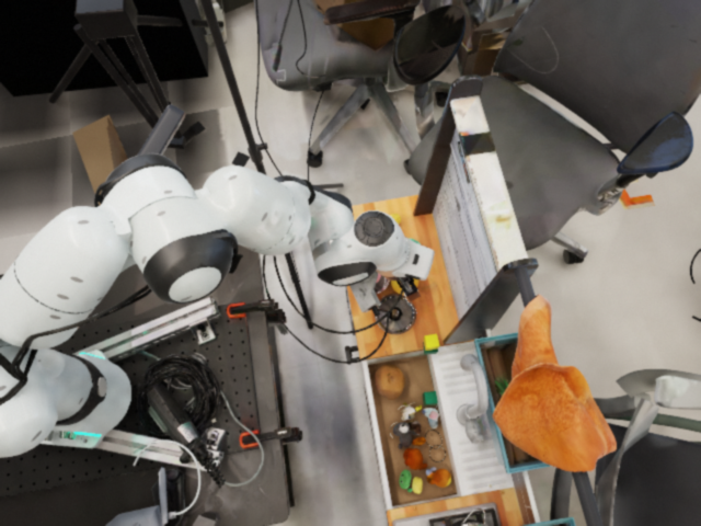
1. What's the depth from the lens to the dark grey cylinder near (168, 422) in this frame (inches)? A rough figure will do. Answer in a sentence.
The z-distance from the camera to the dark grey cylinder near (168, 422) is 41 in.
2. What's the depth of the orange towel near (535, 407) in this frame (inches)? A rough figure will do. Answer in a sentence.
The z-distance from the camera to the orange towel near (535, 407) is 31 in.
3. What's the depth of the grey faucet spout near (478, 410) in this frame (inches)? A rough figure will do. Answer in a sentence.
The z-distance from the camera to the grey faucet spout near (478, 410) is 42 in.
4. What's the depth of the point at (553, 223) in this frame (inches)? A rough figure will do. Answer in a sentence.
The z-distance from the camera to the point at (553, 223) is 59 in.
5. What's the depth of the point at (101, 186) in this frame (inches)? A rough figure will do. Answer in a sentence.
The z-distance from the camera to the point at (101, 186) is 28 in.
